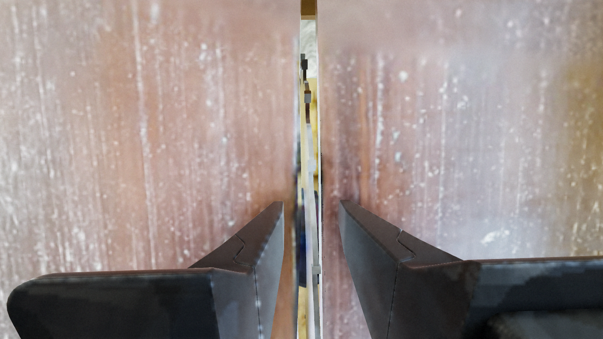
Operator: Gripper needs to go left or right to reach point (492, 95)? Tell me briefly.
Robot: I'd say right.
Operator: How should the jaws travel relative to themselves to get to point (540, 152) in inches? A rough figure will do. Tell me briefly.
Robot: Point (540, 152) is 4 inches right, 1 inch up and 0 inches forward.
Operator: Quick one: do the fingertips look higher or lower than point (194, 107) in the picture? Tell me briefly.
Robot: In the picture, the fingertips appear lower than point (194, 107).
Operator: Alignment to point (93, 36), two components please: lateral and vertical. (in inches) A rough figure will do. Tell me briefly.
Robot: 4 inches left and 3 inches up, roughly.
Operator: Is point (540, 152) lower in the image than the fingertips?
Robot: No.
